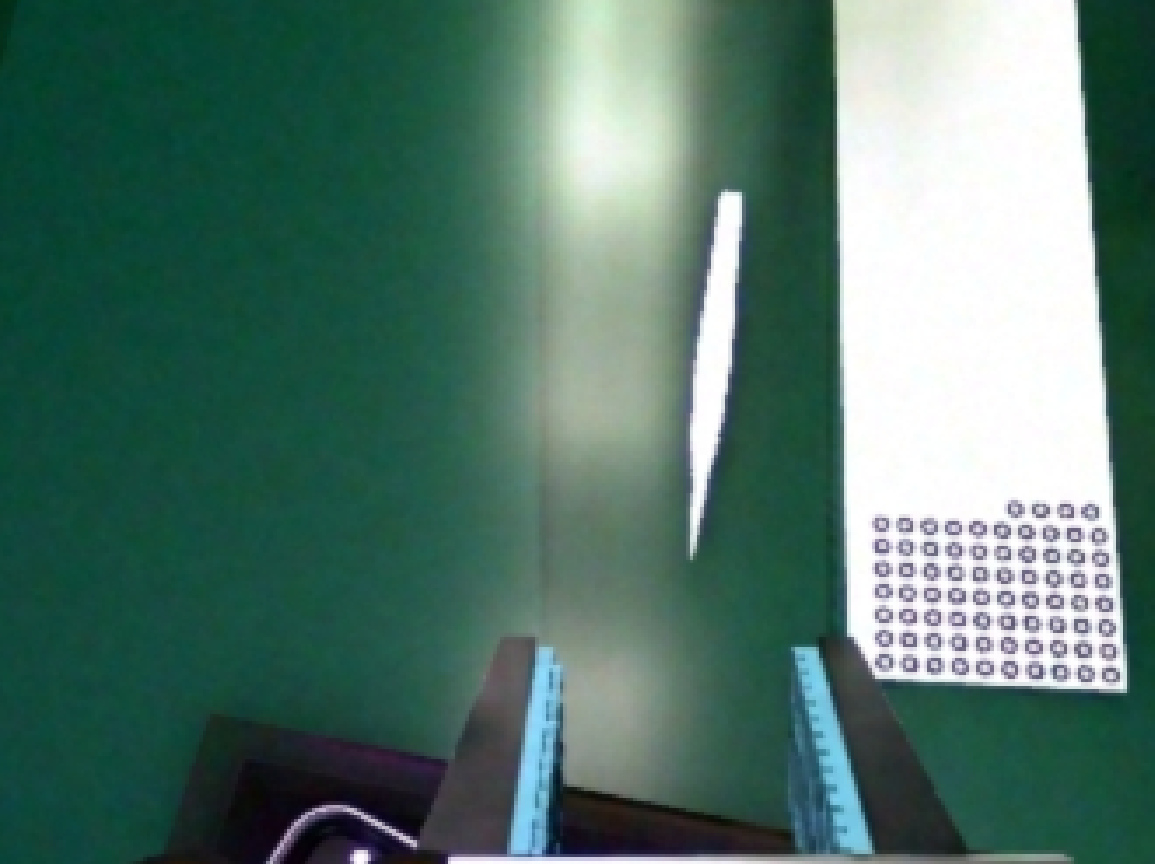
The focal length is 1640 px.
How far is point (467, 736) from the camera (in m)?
0.177
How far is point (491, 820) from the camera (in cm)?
16.0
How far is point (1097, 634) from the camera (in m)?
0.435
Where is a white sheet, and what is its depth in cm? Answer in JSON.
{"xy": [946, 19], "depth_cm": 52.0}
